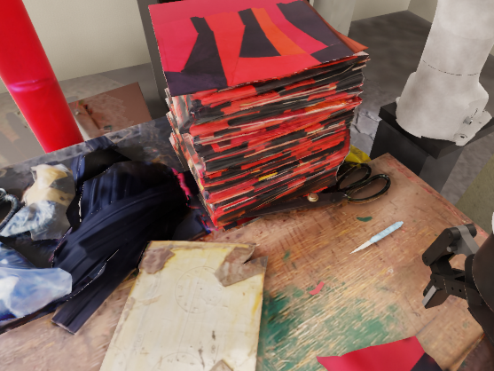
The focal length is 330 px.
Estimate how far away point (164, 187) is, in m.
0.54
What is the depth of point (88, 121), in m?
1.60
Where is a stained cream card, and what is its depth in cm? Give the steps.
Position in the image: (205, 308)
Endpoints: (117, 322), (258, 336)
Span in pixels = sqrt((258 - 117)^2 + (336 - 322)^2) = 142 px
Actual span ≈ 16.8 cm
Depth = focal length * actual span / span in pixels = 330 * 16.8 / 142 = 39.0 cm
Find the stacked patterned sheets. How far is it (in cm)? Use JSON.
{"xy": [262, 182], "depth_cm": 49.3}
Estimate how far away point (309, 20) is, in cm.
48.5
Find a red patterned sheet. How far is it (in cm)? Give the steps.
Position in the image: (270, 26)
Endpoints: (158, 51), (327, 27)
Span in pixels = sqrt((327 - 158)^2 + (51 - 27)^2) = 171 px
Actual span ≈ 22.7 cm
Depth = focal length * actual span / span in pixels = 330 * 22.7 / 171 = 43.8 cm
